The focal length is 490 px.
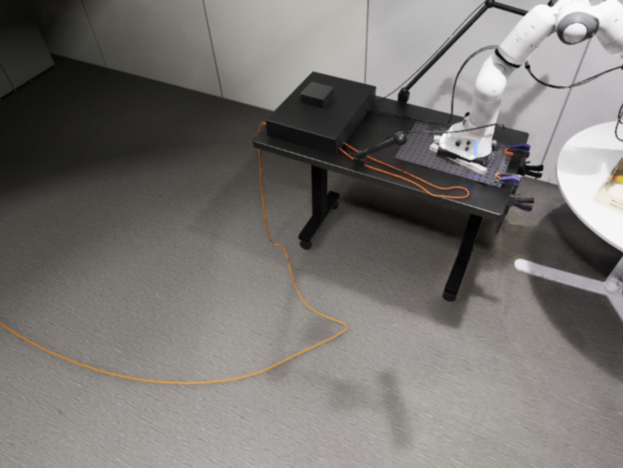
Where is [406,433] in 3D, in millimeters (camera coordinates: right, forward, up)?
(415, 2124, -869)

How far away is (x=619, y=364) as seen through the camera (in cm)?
229.7

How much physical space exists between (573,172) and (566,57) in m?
0.851

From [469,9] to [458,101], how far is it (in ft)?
1.840

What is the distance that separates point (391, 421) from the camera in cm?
216.1

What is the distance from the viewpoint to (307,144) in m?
2.201

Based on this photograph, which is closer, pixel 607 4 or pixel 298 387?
pixel 607 4

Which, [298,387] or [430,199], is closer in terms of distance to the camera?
[430,199]

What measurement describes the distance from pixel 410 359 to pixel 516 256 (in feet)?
3.053

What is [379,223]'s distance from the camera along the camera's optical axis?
9.756 ft

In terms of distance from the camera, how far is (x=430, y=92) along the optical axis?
309.3 cm

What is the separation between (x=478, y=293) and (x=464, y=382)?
532 millimetres

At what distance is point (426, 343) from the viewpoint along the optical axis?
2.414 m

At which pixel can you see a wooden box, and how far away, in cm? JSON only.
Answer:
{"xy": [608, 197], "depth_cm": 194.9}

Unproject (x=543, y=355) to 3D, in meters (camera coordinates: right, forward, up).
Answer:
(1.125, 2.344, -0.589)

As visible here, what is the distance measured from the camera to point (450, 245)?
283.5 cm

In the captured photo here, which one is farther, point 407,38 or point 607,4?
point 407,38

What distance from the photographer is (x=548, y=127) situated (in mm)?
2901
